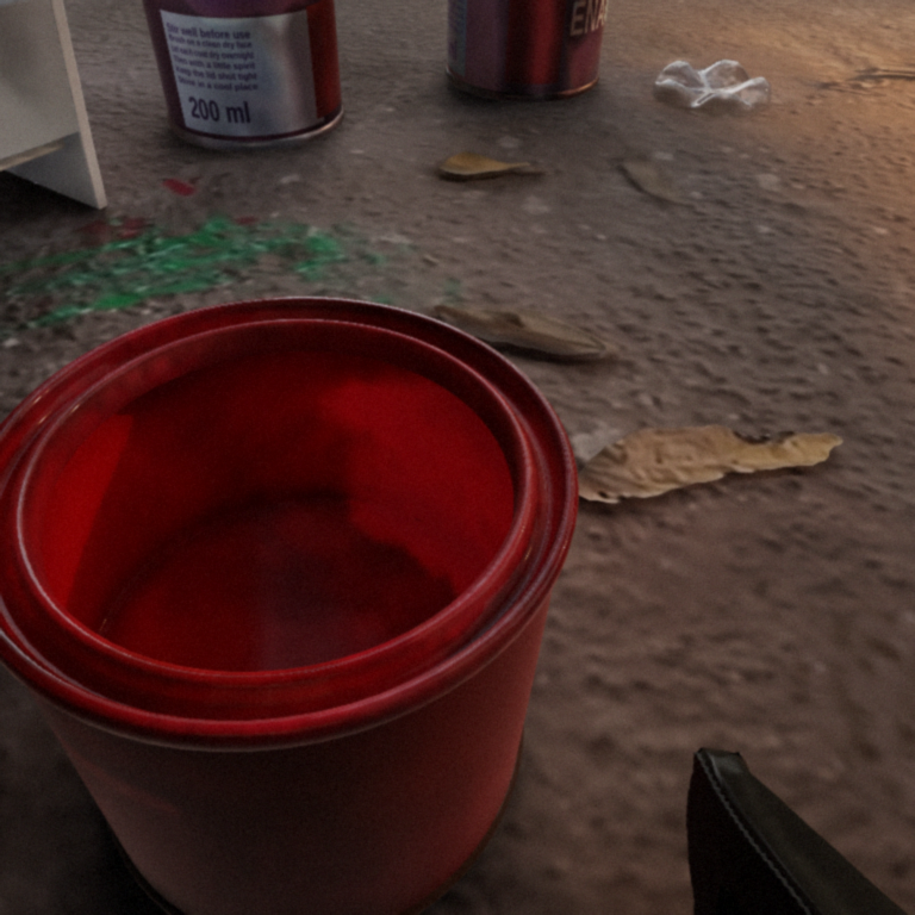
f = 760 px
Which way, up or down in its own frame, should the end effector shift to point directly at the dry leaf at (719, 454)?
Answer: Down
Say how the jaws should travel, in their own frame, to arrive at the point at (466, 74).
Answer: Right: 2.2cm, up: 8.4cm and forward: 36.6cm
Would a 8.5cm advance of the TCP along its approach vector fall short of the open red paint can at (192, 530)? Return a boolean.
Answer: False
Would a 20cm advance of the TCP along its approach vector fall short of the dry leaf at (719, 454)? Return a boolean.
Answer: False
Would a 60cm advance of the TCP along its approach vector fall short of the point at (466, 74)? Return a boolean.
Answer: False
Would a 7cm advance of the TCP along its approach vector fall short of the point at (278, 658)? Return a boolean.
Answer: False
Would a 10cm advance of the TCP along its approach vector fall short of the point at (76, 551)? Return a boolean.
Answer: False
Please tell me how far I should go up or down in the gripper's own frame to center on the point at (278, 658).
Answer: Down: 1.3cm
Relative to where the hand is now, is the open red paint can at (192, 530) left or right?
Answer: left
